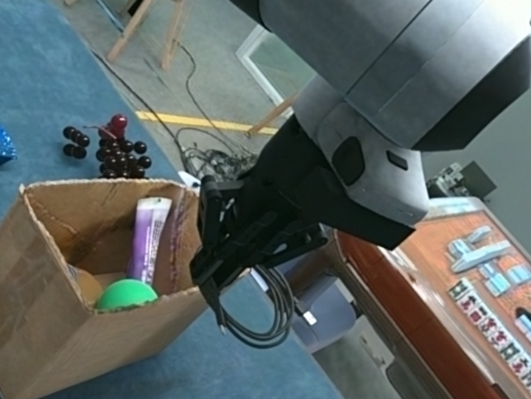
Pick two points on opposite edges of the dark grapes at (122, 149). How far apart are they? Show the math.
Physical size: about 7.1 cm
Edge pixels: (95, 157), (144, 143)
Size in the image = sqrt((144 - 95)^2 + (157 - 143)^2) = 51 px
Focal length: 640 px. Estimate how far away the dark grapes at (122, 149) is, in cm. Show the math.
Distance = focal length * physical size / size in the image = 640 * 7.1 / 51 = 89.1 cm
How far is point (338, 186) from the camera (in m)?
0.419
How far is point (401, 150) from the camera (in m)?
0.439
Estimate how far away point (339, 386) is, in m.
2.328
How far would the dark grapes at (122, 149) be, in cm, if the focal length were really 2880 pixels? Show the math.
Distance = focal length * physical size / size in the image = 2880 * 7.1 / 51 = 400.9 cm
